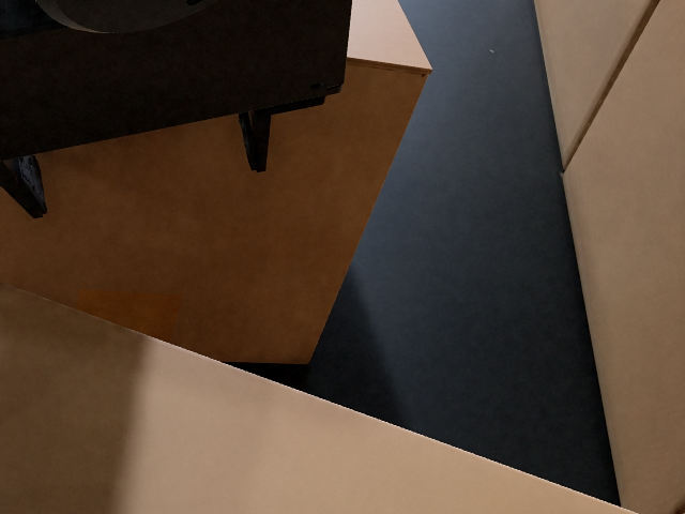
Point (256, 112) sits three hundred ninety-five millimetres from the camera.
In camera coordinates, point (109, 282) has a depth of five hundred thirty-six millimetres.
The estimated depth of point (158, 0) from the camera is one hundred sixty-six millimetres.
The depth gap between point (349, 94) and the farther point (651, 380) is one hundred sixteen millimetres.
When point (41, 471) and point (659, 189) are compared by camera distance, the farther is point (659, 189).
